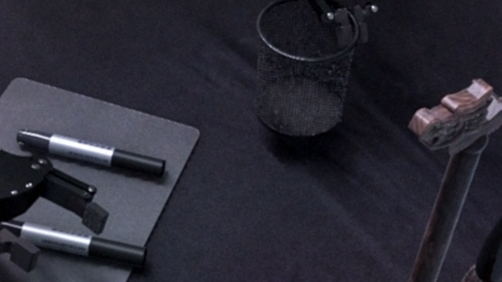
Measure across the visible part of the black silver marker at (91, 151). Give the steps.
Actual span ≈ 10.7 cm
Edge pixels: (49, 142), (164, 169)
Apparent span = √((164 - 49)² + (169 - 142)²) = 118 px
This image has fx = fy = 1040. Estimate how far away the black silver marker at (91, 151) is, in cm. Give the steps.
Depth = focal length · actual span / apparent span = 1040 · 10.7 / 118 = 94.3 cm
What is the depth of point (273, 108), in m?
0.912
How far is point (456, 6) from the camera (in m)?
1.116
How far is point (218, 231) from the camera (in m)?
0.897
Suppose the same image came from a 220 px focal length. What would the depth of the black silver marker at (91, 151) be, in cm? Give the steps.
Depth = focal length · actual span / apparent span = 220 · 10.7 / 118 = 19.9 cm
